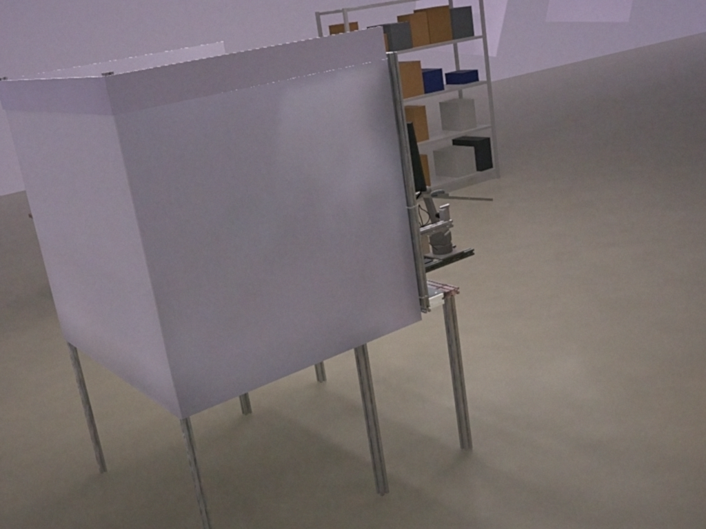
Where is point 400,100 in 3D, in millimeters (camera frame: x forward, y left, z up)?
(3372, -178, 618)

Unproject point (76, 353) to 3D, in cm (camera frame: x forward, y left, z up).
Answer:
(408.3, 126.1, -40.8)

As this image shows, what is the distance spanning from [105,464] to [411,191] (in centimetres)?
202.4

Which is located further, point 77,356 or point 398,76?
point 77,356

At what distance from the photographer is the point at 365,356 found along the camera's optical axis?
3.53 meters

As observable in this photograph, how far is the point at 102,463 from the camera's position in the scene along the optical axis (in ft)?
13.93

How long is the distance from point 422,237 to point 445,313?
414 mm

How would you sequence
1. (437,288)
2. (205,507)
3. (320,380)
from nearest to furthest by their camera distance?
(205,507)
(437,288)
(320,380)

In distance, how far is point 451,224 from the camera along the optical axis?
3.62 metres

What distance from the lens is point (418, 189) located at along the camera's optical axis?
3.54 m

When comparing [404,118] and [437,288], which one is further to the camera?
[437,288]

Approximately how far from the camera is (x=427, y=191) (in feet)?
13.25

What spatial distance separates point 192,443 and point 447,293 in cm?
124.0

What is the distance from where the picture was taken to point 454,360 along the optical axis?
12.551ft

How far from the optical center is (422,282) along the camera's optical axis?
3.57m

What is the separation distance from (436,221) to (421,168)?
604mm

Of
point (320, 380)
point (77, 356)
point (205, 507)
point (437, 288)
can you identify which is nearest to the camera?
point (205, 507)

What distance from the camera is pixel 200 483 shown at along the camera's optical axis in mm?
3164

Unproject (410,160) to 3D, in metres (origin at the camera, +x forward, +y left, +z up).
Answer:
(3.436, -0.221, 0.399)

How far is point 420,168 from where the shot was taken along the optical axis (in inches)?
137.90

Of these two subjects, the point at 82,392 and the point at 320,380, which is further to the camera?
the point at 320,380

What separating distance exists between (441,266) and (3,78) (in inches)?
80.31

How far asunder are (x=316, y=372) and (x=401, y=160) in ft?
5.90
